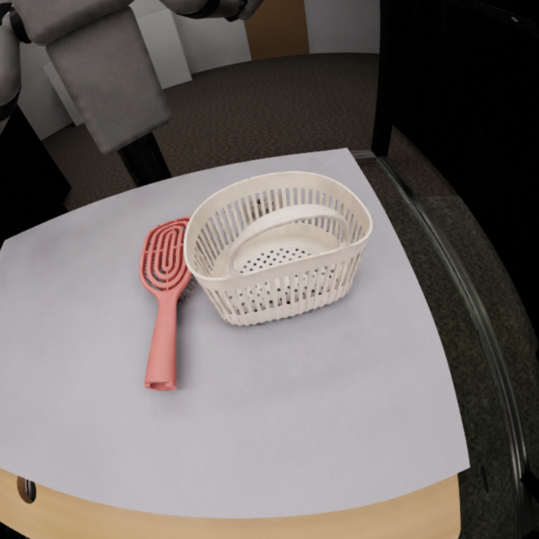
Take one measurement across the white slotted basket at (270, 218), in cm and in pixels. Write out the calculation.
Actual span ≈ 14.3 cm
Opposite edges: (257, 175), (302, 312)
Apparent span = √((302 - 257)² + (312 - 175)²) = 144 px
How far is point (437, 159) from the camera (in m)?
1.16
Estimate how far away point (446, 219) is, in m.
1.10
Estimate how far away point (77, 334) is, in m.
0.33
